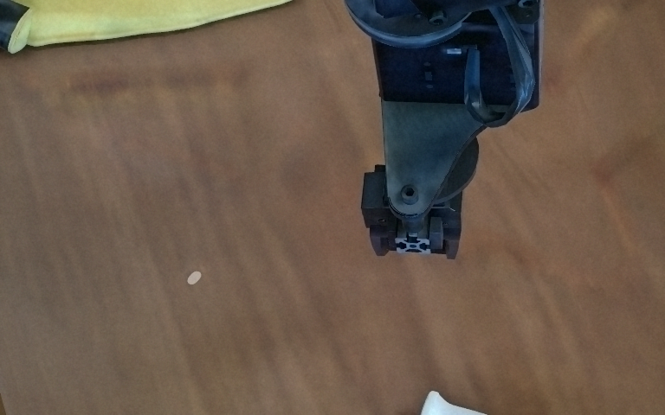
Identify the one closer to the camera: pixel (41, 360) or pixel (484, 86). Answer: Pixel (484, 86).
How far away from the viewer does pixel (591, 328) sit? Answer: ~624 mm.
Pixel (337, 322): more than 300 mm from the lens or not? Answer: Yes.
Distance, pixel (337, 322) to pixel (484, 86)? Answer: ~142 mm.
